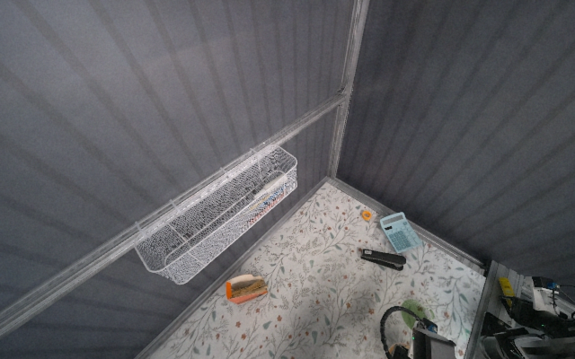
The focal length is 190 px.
Can you tell if the orange coffee box at x=235, y=283 is closer to the camera than the white mesh basket at x=143, y=234?

nope

Who's farther from the camera here, the light blue desk calculator at x=402, y=232 or the spot at pixel x=152, y=201? Reply in plain English.

Ranking the light blue desk calculator at x=402, y=232 and the spot at pixel x=152, y=201 by depth, the farther comes out as the light blue desk calculator at x=402, y=232.

Depth estimate for the black stapler at x=374, y=255, please. Reply in plain English.

Looking through the camera, the black stapler at x=374, y=255 is about 71.6 centimetres away.

